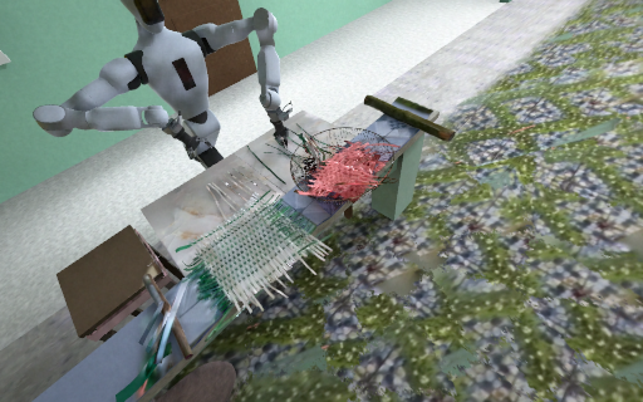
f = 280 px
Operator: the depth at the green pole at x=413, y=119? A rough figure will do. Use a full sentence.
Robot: Relative to the camera, the green pole at x=413, y=119 sits at a depth of 5 feet.
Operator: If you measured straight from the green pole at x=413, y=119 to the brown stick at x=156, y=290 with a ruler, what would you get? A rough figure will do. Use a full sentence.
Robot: The distance of the green pole at x=413, y=119 from the brown stick at x=156, y=290 is about 4 feet.
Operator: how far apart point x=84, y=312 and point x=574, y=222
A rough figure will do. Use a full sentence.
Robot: The segment joining point x=84, y=312 and point x=574, y=222 has a length of 9 feet.
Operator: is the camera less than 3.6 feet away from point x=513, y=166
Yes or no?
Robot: No.
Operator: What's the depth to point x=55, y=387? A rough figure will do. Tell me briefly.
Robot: Along the camera's viewing axis, point x=55, y=387 is 3 feet out.
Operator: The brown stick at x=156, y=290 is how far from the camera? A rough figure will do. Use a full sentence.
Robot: The range from the camera to the brown stick at x=156, y=290 is 3 feet.
